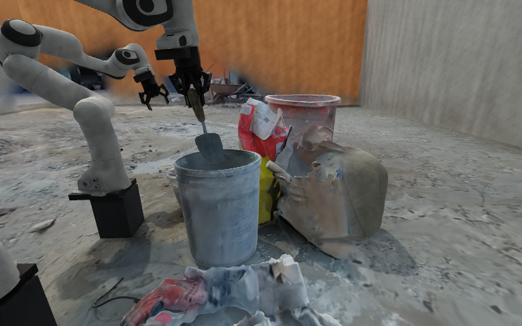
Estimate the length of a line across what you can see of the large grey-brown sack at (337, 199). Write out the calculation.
Physical span ≈ 40.9 cm
Edges: (276, 179), (382, 214)
Apparent span = √((382 - 276)² + (214 - 179)²) = 112 px
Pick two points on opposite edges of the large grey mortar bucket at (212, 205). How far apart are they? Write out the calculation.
Physical span ≈ 27.2 cm
Edges: (182, 208), (258, 208)
Apparent span = 258 - 182 = 76 px
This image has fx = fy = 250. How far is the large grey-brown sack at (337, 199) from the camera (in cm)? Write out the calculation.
Depth = focal length · physical span / apparent span = 250 · 40.9 / 112 = 91.3 cm
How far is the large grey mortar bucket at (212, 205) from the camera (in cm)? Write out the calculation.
Depth = focal length · physical span / apparent span = 250 · 27.2 / 76 = 89.5 cm
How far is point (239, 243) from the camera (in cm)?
90.0
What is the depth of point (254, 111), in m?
1.065
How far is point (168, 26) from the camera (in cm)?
66.5
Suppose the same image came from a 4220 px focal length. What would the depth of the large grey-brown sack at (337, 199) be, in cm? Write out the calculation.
Depth = focal length · physical span / apparent span = 4220 · 40.9 / 112 = 1541.1 cm
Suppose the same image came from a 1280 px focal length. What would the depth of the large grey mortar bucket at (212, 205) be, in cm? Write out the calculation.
Depth = focal length · physical span / apparent span = 1280 · 27.2 / 76 = 458.1 cm
